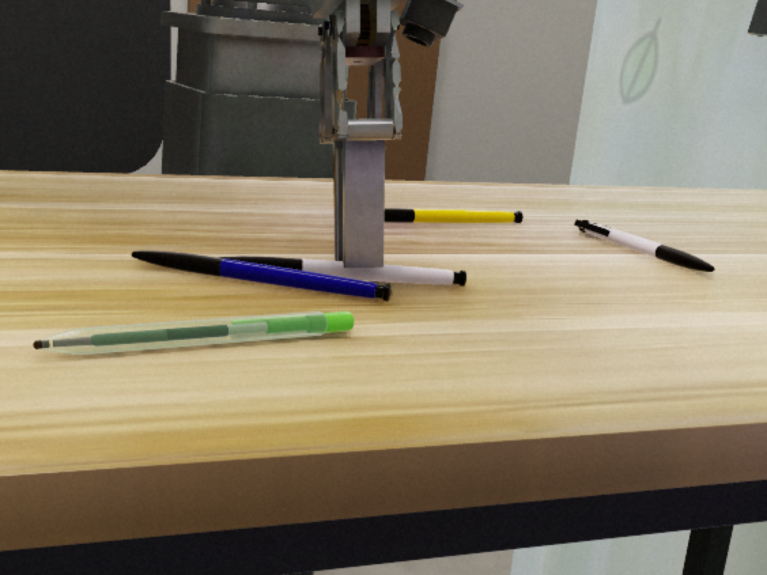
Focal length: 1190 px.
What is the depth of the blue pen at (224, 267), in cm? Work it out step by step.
Real size ~ 14.3 cm
Edge pixels: (132, 253), (392, 293)
Size in pixels = sqrt((392 - 132)**2 + (293 - 253)**2) = 263 px
Distance = focal length * real size / size in pixels = 1190 * 14.3 / 263 = 64.7 cm
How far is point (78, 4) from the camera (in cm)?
197.7
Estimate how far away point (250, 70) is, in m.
1.13
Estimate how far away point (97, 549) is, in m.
0.41
